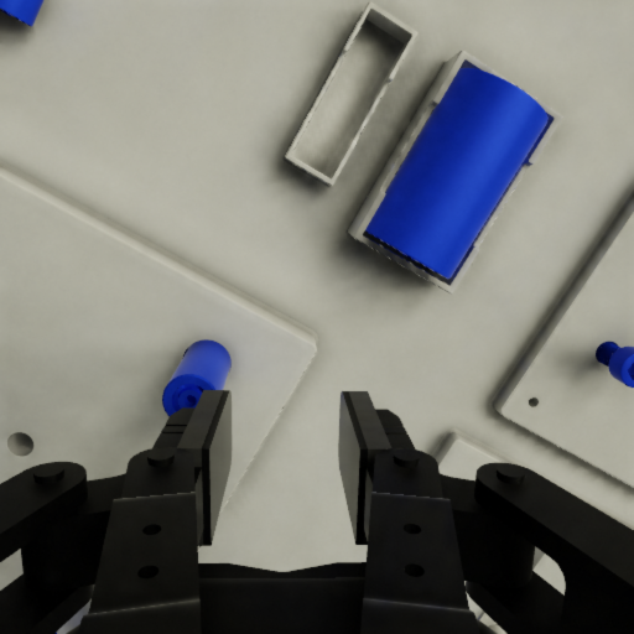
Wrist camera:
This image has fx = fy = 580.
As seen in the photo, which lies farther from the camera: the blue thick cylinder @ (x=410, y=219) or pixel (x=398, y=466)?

The blue thick cylinder @ (x=410, y=219)

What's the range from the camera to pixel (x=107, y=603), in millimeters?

66 mm

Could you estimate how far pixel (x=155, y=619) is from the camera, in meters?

0.060 m

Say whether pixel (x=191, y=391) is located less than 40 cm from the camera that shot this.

Yes

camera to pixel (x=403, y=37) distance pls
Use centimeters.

19.0 cm

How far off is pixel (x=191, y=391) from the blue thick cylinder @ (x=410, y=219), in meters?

0.083 m

